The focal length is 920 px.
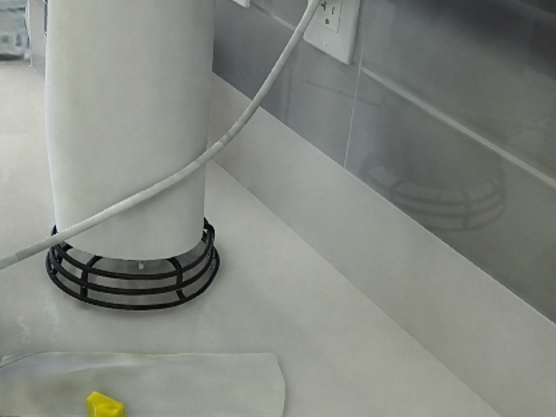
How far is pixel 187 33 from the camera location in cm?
74.4

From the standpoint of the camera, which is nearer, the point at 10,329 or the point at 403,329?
the point at 10,329

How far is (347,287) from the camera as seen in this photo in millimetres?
906

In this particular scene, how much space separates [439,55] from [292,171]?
262 millimetres

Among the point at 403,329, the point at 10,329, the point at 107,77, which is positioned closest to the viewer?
the point at 107,77

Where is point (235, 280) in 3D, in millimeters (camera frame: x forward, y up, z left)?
(897, -71, 42)

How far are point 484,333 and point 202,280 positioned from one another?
0.276 m

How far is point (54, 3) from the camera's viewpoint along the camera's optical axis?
0.742 metres

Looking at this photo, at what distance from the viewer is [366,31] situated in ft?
2.703

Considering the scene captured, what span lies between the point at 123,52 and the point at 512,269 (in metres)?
0.346

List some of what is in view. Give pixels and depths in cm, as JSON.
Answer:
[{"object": "paper towel roll", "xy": [110, 5], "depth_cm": 71.3}, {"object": "white paper strip", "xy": [190, 392], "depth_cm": 73.3}, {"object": "black paper towel holder", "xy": [207, 236], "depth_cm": 92.3}]

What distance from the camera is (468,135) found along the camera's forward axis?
73.7cm

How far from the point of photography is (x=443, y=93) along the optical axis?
2.471ft

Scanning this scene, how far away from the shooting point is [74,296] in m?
0.837

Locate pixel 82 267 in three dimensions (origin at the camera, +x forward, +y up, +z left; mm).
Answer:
(826, -53, 179)

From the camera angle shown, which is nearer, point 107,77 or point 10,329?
point 107,77

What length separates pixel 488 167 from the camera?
2.376 feet

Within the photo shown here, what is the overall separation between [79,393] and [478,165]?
36.1 cm
